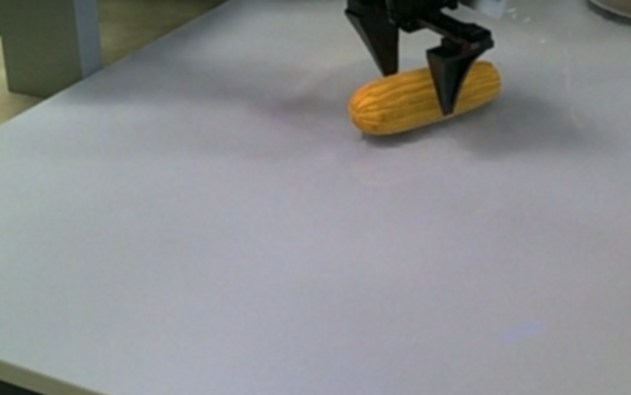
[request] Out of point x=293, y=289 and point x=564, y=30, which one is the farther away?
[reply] Point x=564, y=30.
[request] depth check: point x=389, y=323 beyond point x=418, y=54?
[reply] No.
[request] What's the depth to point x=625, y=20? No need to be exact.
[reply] 1.8 m.
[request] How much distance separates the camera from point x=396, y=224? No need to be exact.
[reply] 1.4 m.
